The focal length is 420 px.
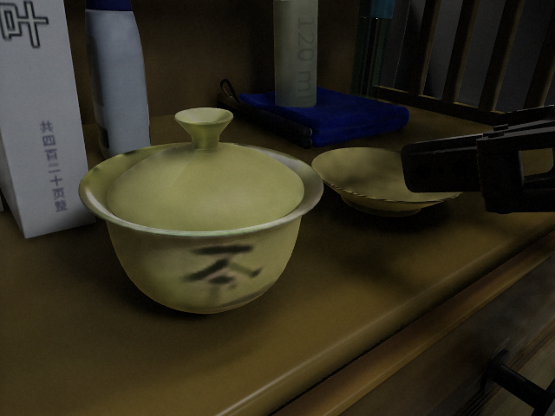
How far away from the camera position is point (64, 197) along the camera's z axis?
0.706ft

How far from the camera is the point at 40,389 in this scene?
0.133 metres

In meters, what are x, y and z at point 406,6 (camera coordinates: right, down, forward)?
(0.339, -0.530, 1.111)

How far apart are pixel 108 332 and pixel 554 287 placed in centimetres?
27.2

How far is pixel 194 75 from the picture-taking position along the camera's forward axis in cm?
45.5

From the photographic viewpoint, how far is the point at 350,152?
30.8 centimetres

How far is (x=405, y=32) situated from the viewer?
1.167 meters

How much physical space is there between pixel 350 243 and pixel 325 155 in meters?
0.090

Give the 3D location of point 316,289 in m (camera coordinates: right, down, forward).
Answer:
(0.017, 0.036, 0.188)

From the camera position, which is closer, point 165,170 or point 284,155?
point 165,170

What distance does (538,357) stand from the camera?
1.094 feet

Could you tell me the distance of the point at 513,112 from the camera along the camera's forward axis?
0.234 m

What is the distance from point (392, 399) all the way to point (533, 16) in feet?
3.811

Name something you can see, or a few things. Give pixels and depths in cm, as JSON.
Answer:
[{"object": "pale yellow tea bowl", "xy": [244, 263], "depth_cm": 14.0}, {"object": "clear bottle", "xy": [373, 61], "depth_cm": 49.0}, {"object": "blue folded towel", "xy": [367, 119], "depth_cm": 39.7}, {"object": "small white bottle", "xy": [116, 87], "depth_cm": 28.5}]

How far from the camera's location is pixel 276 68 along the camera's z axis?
1.488ft

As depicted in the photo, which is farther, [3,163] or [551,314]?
[551,314]

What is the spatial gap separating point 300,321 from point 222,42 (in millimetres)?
375

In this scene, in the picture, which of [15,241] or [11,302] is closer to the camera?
[11,302]
